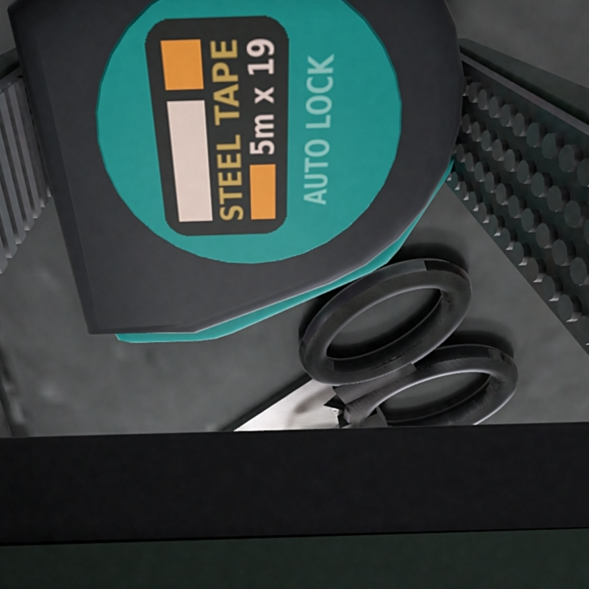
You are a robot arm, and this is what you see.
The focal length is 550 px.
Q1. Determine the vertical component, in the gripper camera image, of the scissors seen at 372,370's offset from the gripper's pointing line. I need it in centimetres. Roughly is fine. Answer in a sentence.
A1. The gripper-frame vertical offset from the gripper line to the scissors seen at 372,370 comes out to 9 centimeters down.

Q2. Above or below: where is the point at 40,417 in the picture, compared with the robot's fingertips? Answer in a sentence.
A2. The point at 40,417 appears below the robot's fingertips in the picture.

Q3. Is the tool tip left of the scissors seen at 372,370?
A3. Yep.

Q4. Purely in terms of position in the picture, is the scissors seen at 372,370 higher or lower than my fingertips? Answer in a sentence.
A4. In the picture, the scissors seen at 372,370 appears lower than the fingertips.

